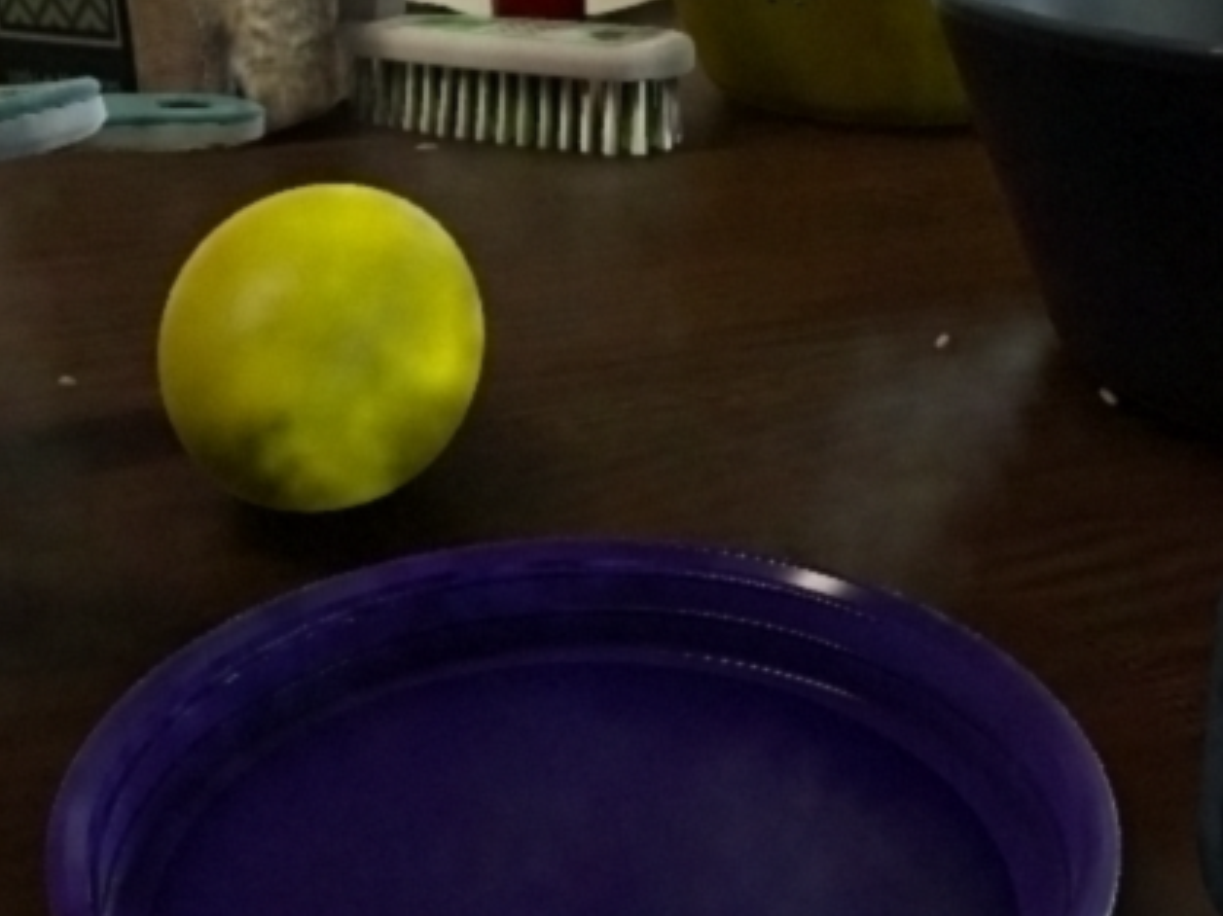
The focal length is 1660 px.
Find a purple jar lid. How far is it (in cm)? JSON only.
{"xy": [710, 879], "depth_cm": 15.8}
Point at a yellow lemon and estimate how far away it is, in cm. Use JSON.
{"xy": [299, 374], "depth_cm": 21.0}
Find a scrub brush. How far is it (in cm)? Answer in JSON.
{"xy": [471, 83], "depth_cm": 46.2}
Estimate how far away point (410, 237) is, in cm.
22.5
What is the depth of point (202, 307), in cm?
21.6
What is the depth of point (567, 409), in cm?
27.5
